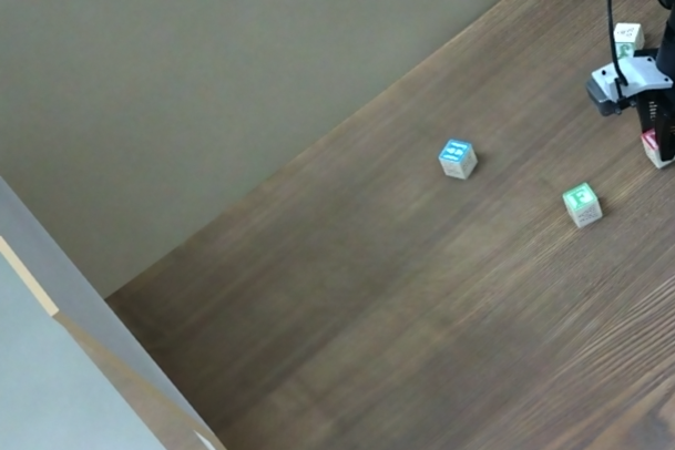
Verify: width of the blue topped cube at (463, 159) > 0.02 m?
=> yes
